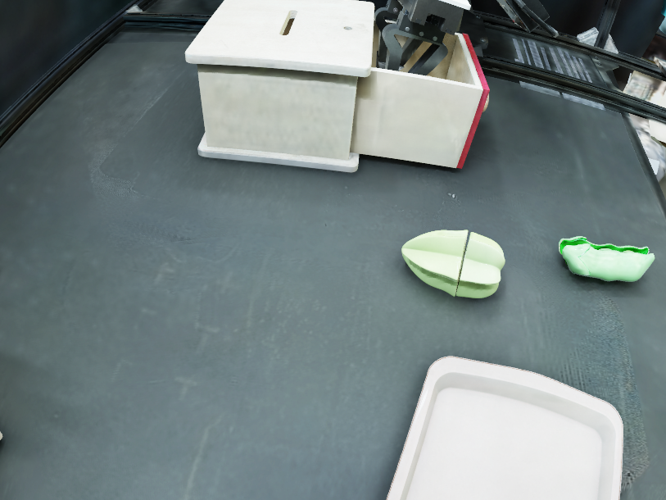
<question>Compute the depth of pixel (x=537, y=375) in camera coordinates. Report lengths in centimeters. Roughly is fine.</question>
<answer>Approx. 30 centimetres</answer>
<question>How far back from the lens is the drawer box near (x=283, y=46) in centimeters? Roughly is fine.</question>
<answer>Approx. 37 centimetres</answer>
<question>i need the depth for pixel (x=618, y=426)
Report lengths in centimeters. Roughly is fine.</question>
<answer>Approx. 28 centimetres</answer>
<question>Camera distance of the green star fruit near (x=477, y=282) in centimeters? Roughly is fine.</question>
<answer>Approx. 33 centimetres</answer>
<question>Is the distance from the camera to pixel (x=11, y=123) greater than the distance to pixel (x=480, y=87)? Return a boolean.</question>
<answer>True</answer>
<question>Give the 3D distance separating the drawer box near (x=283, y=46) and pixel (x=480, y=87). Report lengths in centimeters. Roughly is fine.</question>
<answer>Approx. 17 centimetres</answer>
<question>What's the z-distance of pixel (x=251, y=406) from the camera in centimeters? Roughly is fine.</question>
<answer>Approx. 29 centimetres</answer>
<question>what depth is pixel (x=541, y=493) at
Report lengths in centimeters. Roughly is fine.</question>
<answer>Approx. 26 centimetres</answer>
